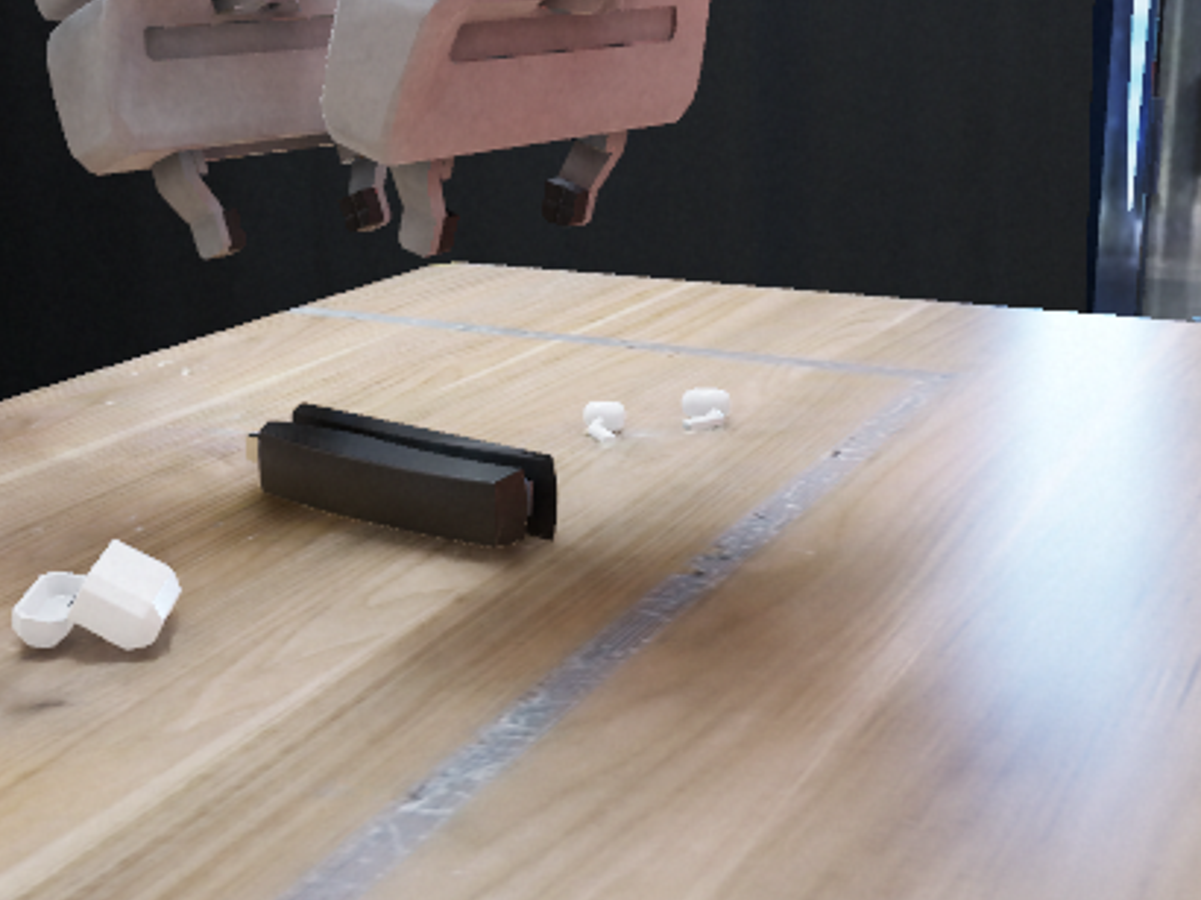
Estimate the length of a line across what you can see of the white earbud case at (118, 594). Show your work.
Actual span ≈ 5.8 cm
Edges: (29, 592), (178, 596)
Span in the image = √((178 − 29)² + (596 − 592)²) = 149 px
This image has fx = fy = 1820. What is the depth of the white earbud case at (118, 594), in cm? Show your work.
Depth = focal length × actual span / span in the image = 1820 × 5.8 / 149 = 70.8 cm
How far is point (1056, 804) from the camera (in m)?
0.538
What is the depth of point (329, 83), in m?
0.688
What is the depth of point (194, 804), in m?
0.552
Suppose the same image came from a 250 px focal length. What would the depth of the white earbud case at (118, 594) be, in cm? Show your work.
Depth = focal length × actual span / span in the image = 250 × 5.8 / 149 = 9.7 cm
